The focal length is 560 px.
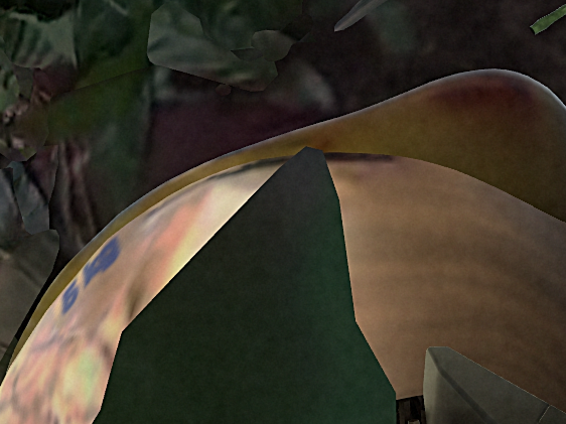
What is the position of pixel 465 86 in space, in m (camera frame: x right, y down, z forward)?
(0.079, -0.055, 0.230)

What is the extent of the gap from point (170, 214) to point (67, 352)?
65 mm

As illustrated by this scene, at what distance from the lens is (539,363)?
13.1 centimetres

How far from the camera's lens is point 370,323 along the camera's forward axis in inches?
5.79

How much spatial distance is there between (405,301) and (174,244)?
85 mm

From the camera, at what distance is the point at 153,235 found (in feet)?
0.671

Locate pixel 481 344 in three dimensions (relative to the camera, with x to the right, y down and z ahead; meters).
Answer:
(0.051, 0.035, 0.136)

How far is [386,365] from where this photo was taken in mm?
141

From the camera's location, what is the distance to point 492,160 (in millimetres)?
203

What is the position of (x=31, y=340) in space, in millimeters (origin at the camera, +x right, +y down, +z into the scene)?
(-112, 57, 230)

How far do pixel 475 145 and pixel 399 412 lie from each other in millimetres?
132

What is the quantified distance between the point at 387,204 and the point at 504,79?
0.331 ft

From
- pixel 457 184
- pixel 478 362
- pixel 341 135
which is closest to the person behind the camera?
pixel 478 362

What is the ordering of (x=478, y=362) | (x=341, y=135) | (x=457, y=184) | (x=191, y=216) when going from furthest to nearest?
1. (x=341, y=135)
2. (x=191, y=216)
3. (x=457, y=184)
4. (x=478, y=362)

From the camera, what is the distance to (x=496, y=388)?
0.076 meters

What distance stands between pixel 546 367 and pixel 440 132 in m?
0.114

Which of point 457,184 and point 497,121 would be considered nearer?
point 457,184

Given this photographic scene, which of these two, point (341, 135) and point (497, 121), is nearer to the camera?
point (497, 121)

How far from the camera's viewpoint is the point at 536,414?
65mm

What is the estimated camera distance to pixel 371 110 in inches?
9.85

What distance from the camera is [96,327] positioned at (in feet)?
0.603
